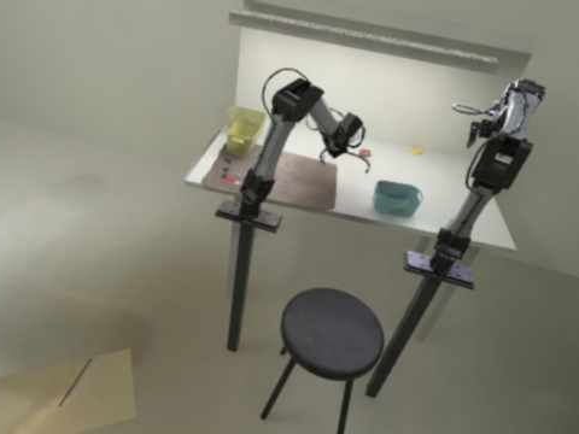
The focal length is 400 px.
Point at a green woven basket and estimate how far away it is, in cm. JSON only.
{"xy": [237, 111], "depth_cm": 181.4}
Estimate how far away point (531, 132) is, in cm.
211.0
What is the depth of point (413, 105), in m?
1.815
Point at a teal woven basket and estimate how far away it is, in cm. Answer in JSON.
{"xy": [395, 200], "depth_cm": 138.4}
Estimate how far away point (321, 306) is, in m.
1.432
